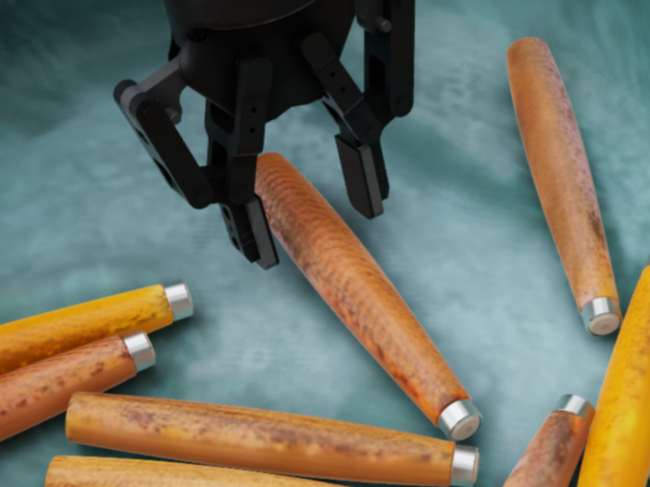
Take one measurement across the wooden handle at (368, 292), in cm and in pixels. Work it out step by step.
True span ≈ 2.8 cm
Opposite edges: (338, 317), (387, 277)
Span in pixels = √((387 − 338)² + (317 − 277)²) = 63 px
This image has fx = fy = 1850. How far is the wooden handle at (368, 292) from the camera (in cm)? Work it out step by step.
Distance from the camera = focal length × true span / span in pixels = 1850 × 2.8 / 63 = 82.2 cm
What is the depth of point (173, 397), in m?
0.815
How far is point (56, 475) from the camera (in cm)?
76.0
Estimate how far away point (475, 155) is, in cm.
91.4
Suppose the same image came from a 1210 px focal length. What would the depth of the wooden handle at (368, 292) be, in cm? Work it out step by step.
Distance from the camera = focal length × true span / span in pixels = 1210 × 2.8 / 63 = 53.8 cm
